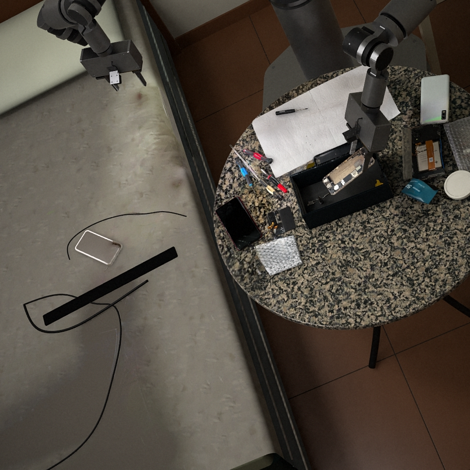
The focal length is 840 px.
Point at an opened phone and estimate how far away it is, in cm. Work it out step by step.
Position in the image: (421, 160)
Endpoints: (411, 154), (441, 150)
Apparent size = √((441 − 411)² + (154 − 150)²) = 30 px
Physical size ≈ 7.5 cm
Distance from the camera = focal length × physical size / apparent size = 840 × 7.5 / 30 = 210.0 cm
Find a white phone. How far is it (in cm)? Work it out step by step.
Position in the image: (433, 88)
Endpoints: (421, 99), (449, 99)
Apparent size = 449 − 421 = 28 px
Physical size ≈ 7.5 cm
Distance from the camera = focal length × physical size / apparent size = 840 × 7.5 / 28 = 225.0 cm
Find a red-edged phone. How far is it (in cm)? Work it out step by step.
Position in the image: (245, 235)
Endpoints: (226, 231), (251, 215)
Apparent size = √((251 − 226)² + (231 − 215)²) = 30 px
Physical size ≈ 7.9 cm
Distance from the camera = focal length × physical size / apparent size = 840 × 7.9 / 30 = 221.2 cm
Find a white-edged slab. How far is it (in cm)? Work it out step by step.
Position in the image: (86, 246)
Endpoints: (93, 258), (103, 236)
Apparent size = √((103 − 93)² + (258 − 236)²) = 24 px
Physical size ≈ 7.8 cm
Distance from the camera = focal length × physical size / apparent size = 840 × 7.8 / 24 = 273.0 cm
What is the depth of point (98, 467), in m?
2.38
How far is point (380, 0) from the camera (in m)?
3.48
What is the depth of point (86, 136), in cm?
298.0
